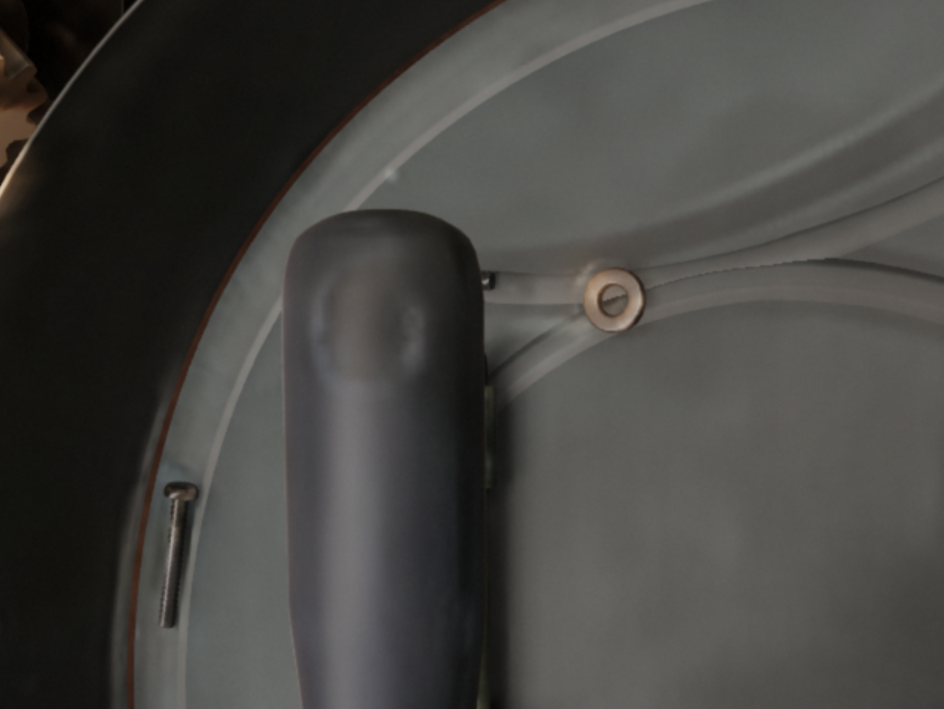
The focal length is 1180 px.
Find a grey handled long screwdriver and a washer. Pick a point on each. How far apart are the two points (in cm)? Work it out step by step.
Grey handled long screwdriver: at (389, 515), depth ≈ 12.9 cm
Washer: at (631, 285), depth ≈ 21.9 cm
Offset across the image ≈ 5.2 cm
Depth offset = 21.9 - 12.9 = 9.0 cm
Distance = √(offset across the image² + depth offset²) = √(5.2² + 9.0²) = 10.4 cm
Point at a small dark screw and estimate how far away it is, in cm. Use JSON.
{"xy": [168, 612], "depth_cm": 27.6}
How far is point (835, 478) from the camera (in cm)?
20.2
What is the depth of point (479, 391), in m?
0.136
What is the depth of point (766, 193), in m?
0.210
